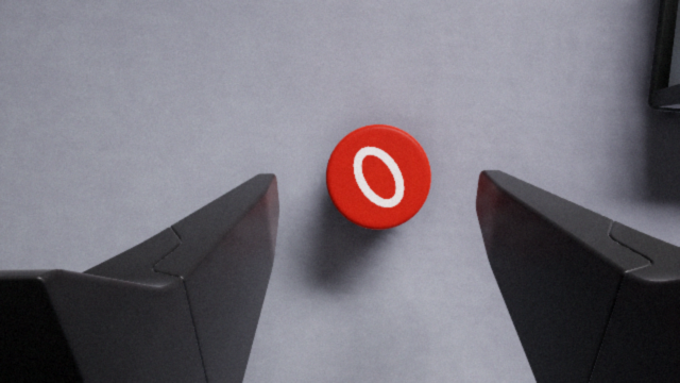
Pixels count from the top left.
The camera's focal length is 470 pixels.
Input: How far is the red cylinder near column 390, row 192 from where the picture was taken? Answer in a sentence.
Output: The distance between the lens and the red cylinder near column 390, row 192 is 126 mm.
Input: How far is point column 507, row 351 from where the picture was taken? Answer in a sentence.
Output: The distance between the lens and point column 507, row 351 is 154 mm.
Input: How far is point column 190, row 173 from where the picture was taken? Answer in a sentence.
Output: The distance between the lens and point column 190, row 173 is 156 mm.
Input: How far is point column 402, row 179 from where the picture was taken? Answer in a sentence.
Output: The distance between the lens and point column 402, row 179 is 126 mm.
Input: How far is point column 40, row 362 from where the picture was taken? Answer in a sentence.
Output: The distance between the lens and point column 40, row 362 is 42 mm.
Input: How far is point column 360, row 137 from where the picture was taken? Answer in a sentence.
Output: The distance between the lens and point column 360, row 137 is 126 mm.
